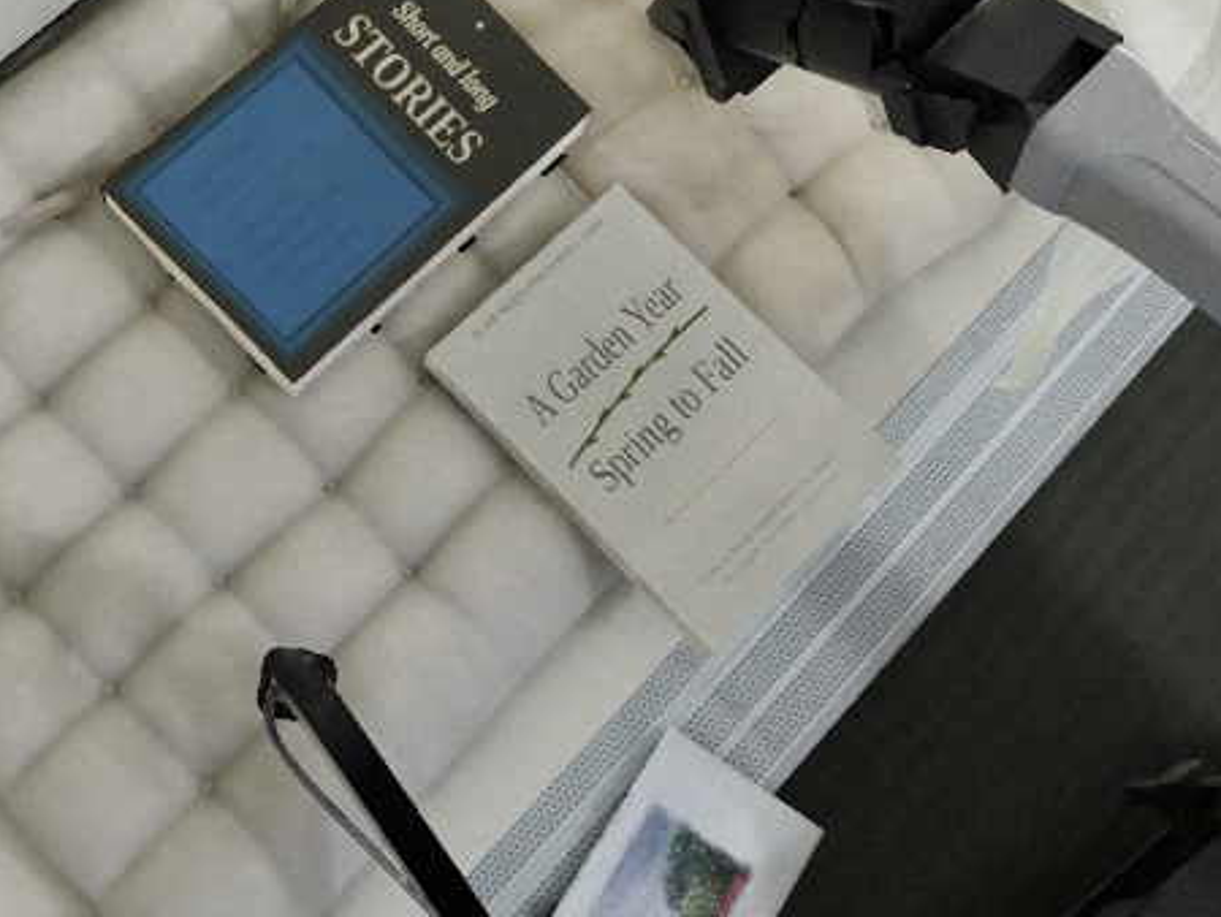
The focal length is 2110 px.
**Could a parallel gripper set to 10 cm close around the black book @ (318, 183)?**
nope

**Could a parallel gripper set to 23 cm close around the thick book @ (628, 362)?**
yep

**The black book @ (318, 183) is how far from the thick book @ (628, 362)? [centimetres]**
18.1

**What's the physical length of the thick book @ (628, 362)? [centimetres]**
20.4

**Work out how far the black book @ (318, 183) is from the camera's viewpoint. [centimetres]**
106.4

